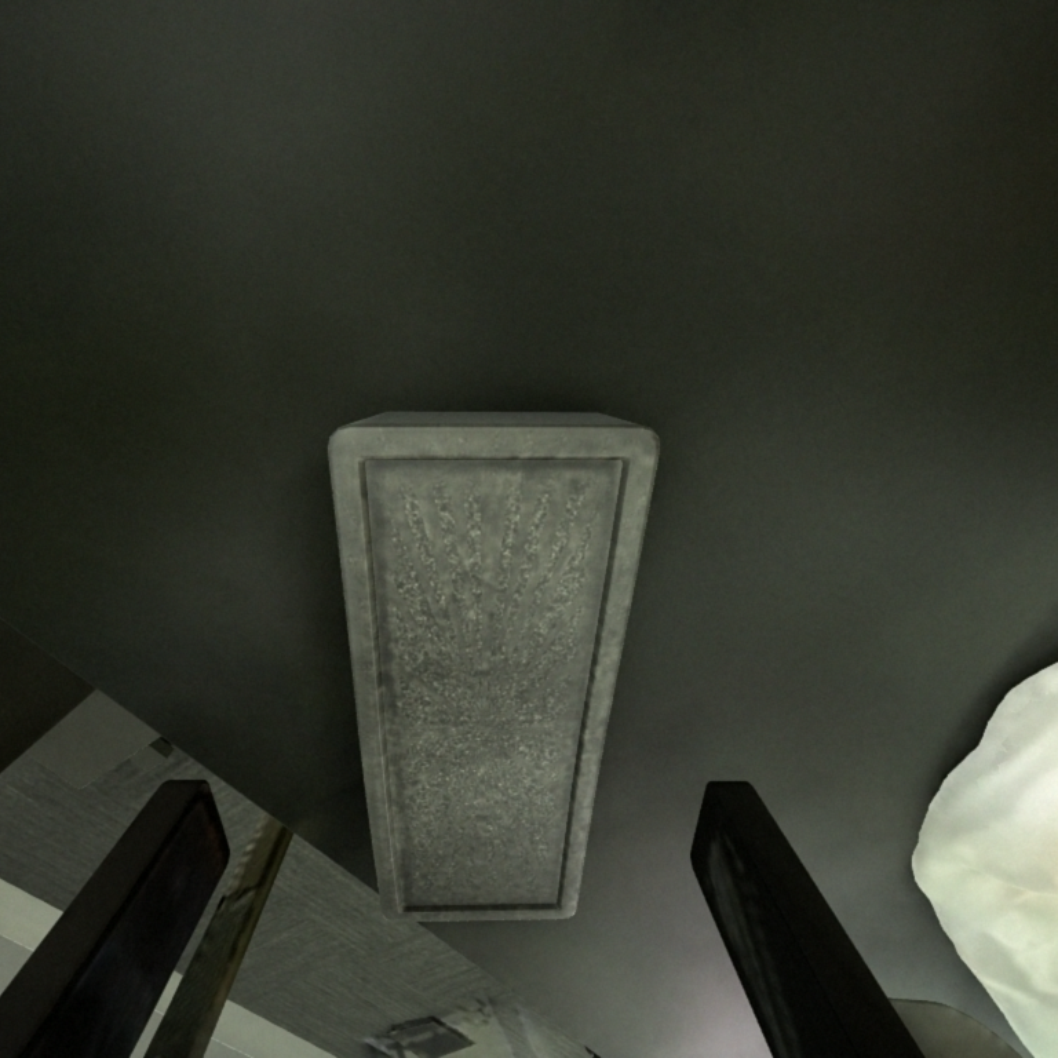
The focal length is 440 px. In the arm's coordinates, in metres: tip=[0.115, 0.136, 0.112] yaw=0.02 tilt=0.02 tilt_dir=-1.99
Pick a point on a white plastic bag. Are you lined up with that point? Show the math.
White plastic bag: pixel (1009, 923)
Spot straight below the gripper: (465, 666)
Gap right in the picture: about 0.174 m
Gap up in the picture: about -0.093 m
Picture right, in the arm's axes = (cos(yaw), sin(yaw)) = (cos(0.02), sin(0.02)) = (1.000, 0.020)
Picture up, in the arm's axes = (-sin(yaw), cos(yaw)) = (-0.020, 1.000)
Move = gap right * picture right + gap up * picture up = 0.174 * (1.000, 0.020) + (-0.093) * (-0.020, 1.000) = (0.176, -0.090) m
Goal = tip + move = (0.115, 0.136) + (0.176, -0.090) = (0.291, 0.046) m
Length of the move = sqrt(0.176^2 + (-0.090)^2) = 0.198 m
Lined up (within 0.02 m)? 0.198 >= 0.02, so no
